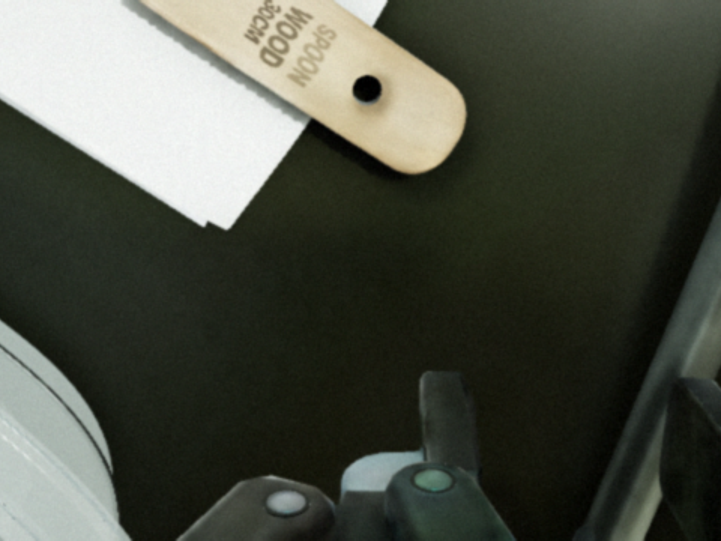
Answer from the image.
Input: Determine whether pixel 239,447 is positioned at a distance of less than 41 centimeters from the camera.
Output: yes
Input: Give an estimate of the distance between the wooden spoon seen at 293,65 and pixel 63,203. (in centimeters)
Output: My estimate is 6.3 centimeters.
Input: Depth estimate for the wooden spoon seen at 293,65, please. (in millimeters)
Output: Estimated at 193 millimeters.
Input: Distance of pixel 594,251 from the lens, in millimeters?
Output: I'd estimate 214 millimeters.
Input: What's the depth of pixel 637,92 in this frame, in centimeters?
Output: I'd say 20.4 centimeters.
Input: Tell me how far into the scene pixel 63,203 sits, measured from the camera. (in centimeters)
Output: Depth: 21.3 centimeters.
